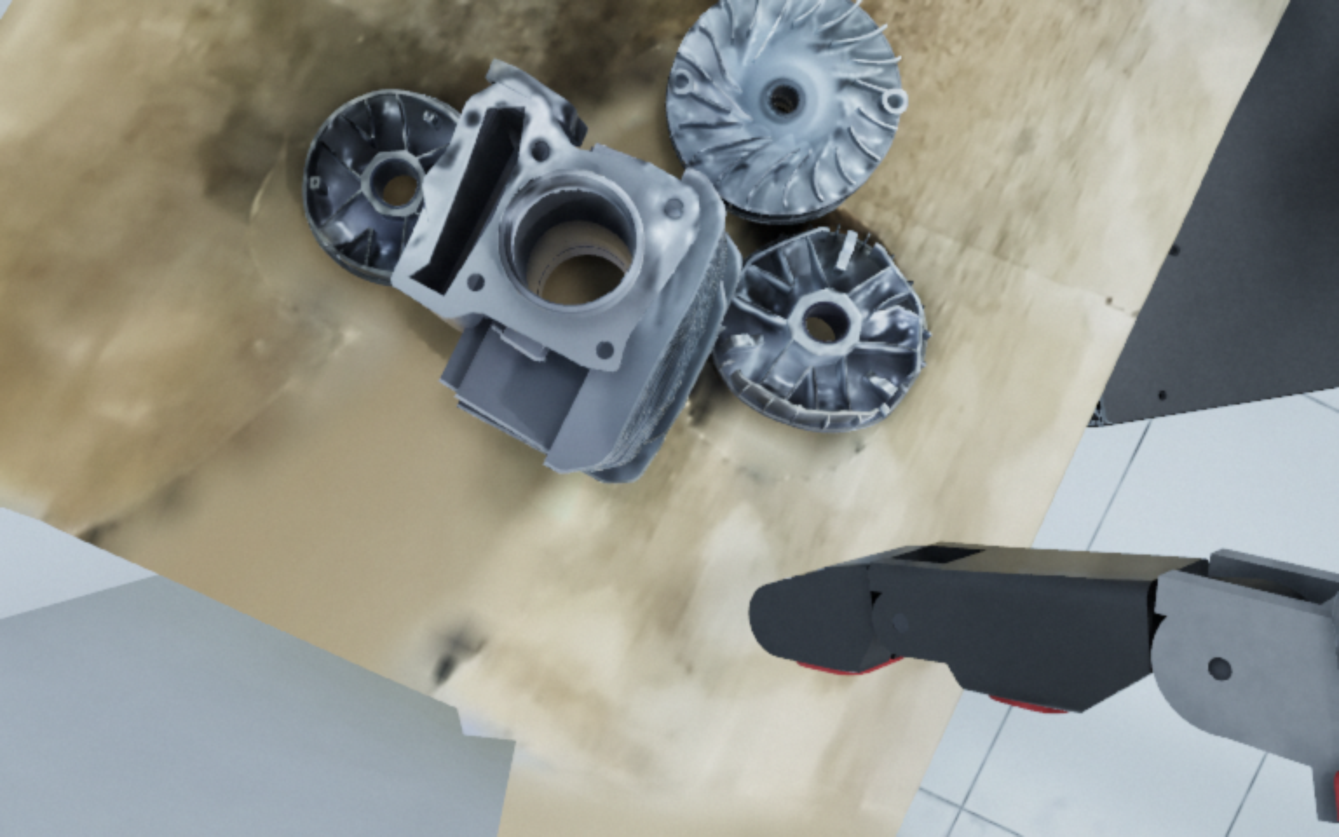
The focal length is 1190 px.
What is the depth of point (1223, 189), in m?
1.21
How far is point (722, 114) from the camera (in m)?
0.63
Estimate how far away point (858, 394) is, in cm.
66.0
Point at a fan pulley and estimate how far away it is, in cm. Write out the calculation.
Pixel: (867, 105)
Opposite edges: (666, 107), (906, 107)
Span in the image = 906 − 666 = 240 px
Physical span ≈ 12.7 cm
Distance from the camera = focal length × physical span ÷ span in the image = 1190 × 12.7 ÷ 240 = 63.0 cm
